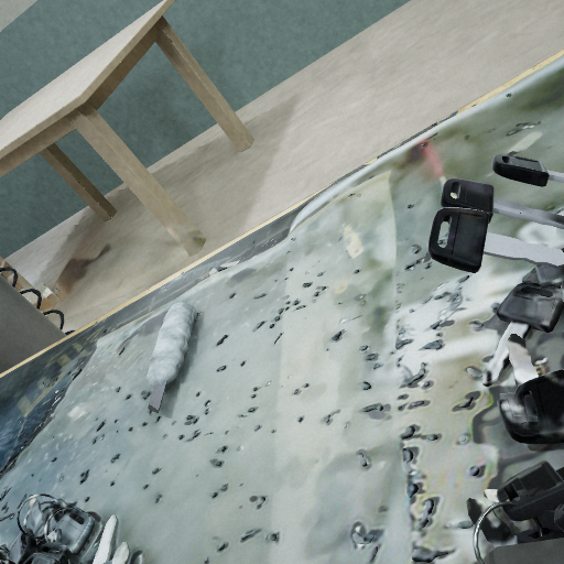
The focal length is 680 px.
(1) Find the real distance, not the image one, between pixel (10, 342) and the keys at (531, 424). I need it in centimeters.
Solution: 85.0 cm
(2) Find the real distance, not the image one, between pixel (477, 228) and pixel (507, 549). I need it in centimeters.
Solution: 11.7 cm
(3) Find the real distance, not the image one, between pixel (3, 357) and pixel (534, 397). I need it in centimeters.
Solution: 85.2 cm
